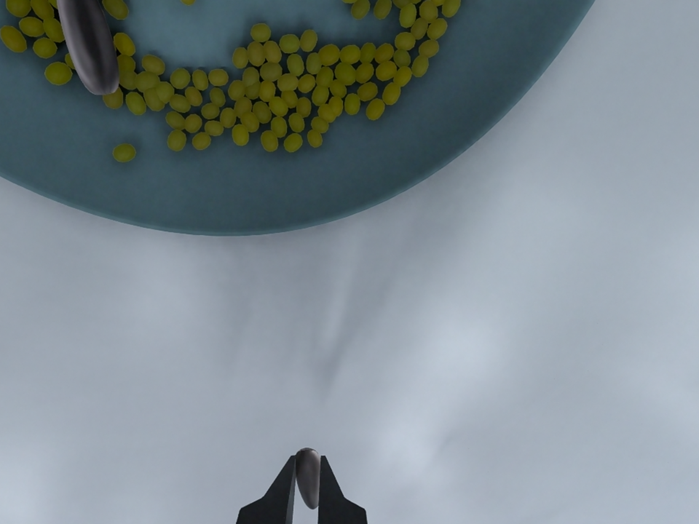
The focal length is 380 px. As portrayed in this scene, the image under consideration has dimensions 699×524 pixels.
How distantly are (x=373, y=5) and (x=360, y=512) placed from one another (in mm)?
131

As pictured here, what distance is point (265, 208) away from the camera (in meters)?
0.102

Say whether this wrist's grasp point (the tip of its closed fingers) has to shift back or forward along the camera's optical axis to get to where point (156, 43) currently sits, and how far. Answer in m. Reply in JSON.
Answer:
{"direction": "back", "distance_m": 0.044}

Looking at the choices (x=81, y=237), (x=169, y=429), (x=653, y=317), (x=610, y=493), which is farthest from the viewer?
(x=610, y=493)

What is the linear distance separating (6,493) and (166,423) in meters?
0.085

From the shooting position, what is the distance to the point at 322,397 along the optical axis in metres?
0.171

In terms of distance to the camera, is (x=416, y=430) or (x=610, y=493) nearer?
(x=416, y=430)

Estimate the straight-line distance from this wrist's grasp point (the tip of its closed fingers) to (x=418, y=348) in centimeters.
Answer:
6.4

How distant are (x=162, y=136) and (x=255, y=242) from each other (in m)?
0.044

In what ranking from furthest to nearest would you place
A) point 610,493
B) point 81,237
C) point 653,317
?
point 610,493, point 653,317, point 81,237

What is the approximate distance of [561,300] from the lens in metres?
0.169

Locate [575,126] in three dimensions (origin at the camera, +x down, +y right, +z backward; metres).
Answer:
(-0.045, 0.074, -0.130)

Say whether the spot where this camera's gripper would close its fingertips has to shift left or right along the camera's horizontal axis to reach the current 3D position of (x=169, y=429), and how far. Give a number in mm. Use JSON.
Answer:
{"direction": "left", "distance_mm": 66}

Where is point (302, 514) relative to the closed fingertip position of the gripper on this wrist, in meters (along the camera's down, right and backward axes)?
(0.072, -0.013, -0.078)

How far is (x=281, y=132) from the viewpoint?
101 mm

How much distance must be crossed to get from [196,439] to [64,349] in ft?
0.229

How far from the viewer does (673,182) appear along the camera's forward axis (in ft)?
0.490

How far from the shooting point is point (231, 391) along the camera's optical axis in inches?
6.26

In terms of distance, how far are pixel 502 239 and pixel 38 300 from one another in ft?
0.549

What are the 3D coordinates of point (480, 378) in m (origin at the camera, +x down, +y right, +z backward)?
(0.056, 0.061, -0.184)

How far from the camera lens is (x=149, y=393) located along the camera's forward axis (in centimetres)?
15.1

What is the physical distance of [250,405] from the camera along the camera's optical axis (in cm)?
16.5

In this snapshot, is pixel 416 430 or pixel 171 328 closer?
pixel 171 328

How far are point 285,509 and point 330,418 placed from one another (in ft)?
0.265

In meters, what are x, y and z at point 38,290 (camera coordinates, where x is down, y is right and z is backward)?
(0.009, -0.105, -0.121)

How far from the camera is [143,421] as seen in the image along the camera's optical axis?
0.517ft

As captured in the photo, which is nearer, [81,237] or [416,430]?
[81,237]
